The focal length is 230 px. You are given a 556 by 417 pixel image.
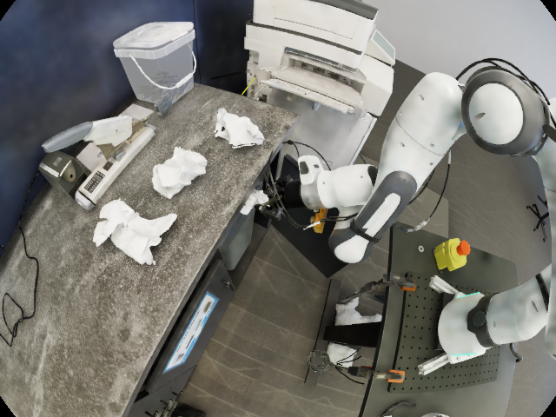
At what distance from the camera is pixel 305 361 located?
106.1 cm

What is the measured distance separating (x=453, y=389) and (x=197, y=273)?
72.9cm

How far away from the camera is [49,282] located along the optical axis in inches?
13.86

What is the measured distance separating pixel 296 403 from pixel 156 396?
2.638 ft

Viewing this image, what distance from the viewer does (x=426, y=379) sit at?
1.193ft

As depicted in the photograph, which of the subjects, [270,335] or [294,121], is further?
[270,335]

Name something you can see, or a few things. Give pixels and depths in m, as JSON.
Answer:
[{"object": "heavy duty stapler", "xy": [120, 131], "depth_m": 0.484}, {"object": "drawer", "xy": [161, 398], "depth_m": 0.540}, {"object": "clear plastic bucket", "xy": [162, 61], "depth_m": 0.506}, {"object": "white crumpled paper", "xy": [177, 173], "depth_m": 0.466}, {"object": "dark electric pencil sharpener", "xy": [58, 168], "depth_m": 0.398}]

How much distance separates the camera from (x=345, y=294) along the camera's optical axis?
1.271 m

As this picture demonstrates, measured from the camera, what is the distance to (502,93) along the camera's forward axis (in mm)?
133

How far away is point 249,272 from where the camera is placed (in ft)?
4.235

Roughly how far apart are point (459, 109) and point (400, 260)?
40.4cm

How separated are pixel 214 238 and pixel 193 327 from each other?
1.132 feet

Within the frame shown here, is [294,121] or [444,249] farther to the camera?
[294,121]

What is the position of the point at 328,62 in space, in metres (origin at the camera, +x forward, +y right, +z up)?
(0.813, 0.211, 0.609)

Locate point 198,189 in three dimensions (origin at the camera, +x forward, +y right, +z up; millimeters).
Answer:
(525, -188, 44)

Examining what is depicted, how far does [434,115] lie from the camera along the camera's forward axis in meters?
0.258

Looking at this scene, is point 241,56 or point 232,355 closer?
point 232,355

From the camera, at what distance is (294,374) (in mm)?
1020
